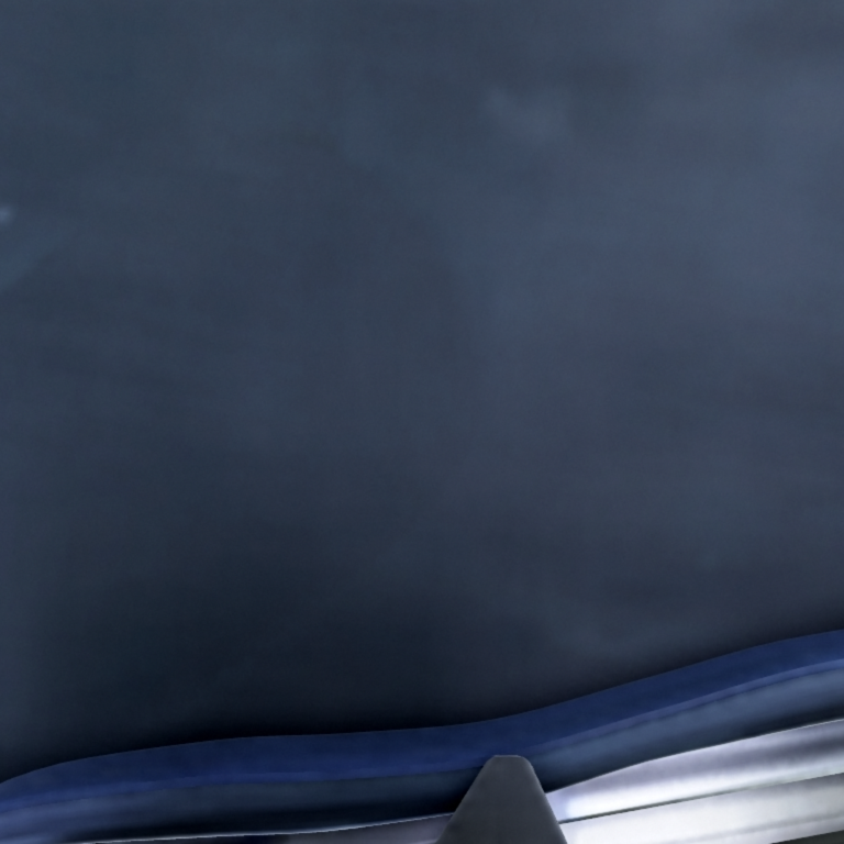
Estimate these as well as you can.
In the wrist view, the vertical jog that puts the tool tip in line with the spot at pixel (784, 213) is 0.06 m up.
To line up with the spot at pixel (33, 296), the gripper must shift left.
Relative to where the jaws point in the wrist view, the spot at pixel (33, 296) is 0.05 m up.
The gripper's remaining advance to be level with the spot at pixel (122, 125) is 0.04 m.
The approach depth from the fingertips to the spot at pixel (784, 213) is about 0.04 m.
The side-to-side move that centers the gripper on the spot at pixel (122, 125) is 0.05 m to the left.
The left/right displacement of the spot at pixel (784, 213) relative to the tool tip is 0.04 m to the right.
